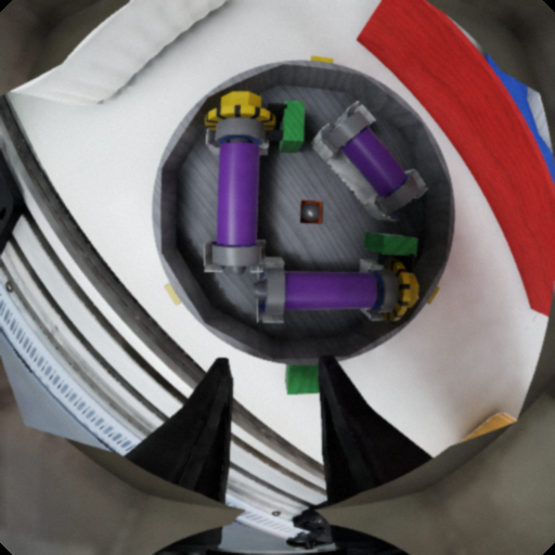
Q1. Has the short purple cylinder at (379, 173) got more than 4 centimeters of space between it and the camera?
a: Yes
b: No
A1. a

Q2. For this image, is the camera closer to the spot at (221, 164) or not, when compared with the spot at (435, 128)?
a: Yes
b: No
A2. a

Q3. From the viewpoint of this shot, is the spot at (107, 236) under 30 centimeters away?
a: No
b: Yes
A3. b

